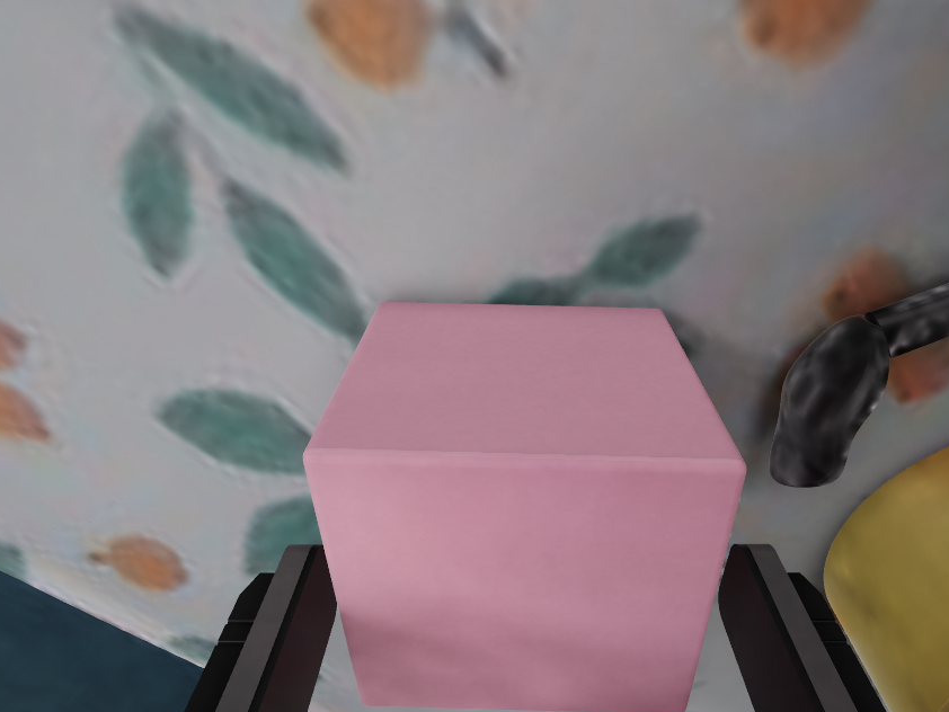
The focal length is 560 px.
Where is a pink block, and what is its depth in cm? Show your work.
Pixel: (540, 578)
Opposite edges: (313, 502), (735, 513)
Size in pixels = √((735 − 313)² + (513 − 502)²) = 422 px
Real size ≈ 6.9 cm
Depth = focal length × real size / size in pixels = 560 × 6.9 / 422 = 9.2 cm
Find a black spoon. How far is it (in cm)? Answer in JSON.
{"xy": [854, 356], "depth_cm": 12.4}
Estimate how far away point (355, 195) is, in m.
0.125
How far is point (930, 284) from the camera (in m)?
0.134
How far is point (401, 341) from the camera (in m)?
0.118
